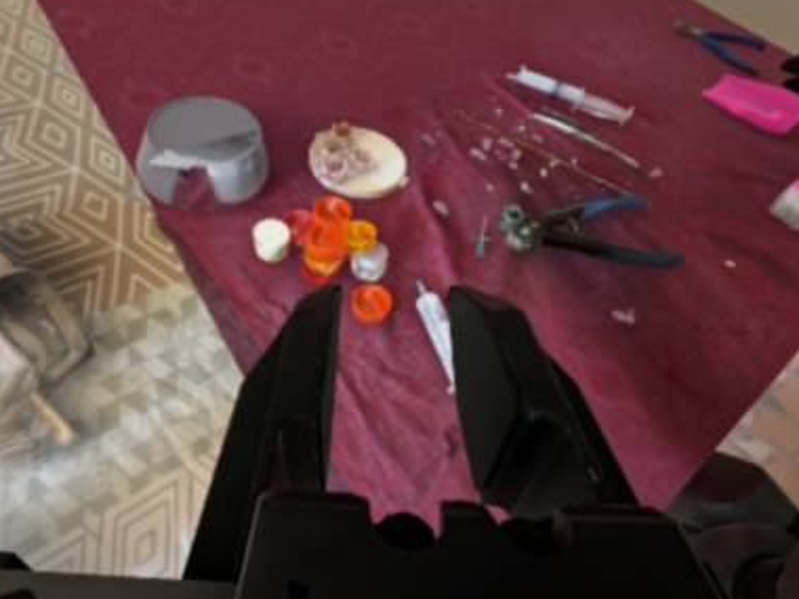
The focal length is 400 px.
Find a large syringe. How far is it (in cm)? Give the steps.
Position in the image: (522, 80)
Endpoints: (506, 77), (630, 116)
Span in the image = √((630 − 506)² + (116 − 77)²) = 130 px
Actual span ≈ 15.3 cm
Distance = focal length × actual span / span in the image = 400 × 15.3 / 130 = 47.1 cm
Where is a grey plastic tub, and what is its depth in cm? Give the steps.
Position in the image: (177, 146)
Endpoints: (138, 153), (264, 153)
Span in the image = 264 − 138 = 126 px
Actual span ≈ 10.1 cm
Distance = focal length × actual span / span in the image = 400 × 10.1 / 126 = 32.1 cm
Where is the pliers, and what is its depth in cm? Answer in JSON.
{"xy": [522, 238], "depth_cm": 35.4}
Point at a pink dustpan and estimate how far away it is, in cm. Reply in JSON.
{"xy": [774, 106], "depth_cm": 57.0}
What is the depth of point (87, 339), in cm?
26.1
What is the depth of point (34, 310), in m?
0.27
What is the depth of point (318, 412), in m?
0.06
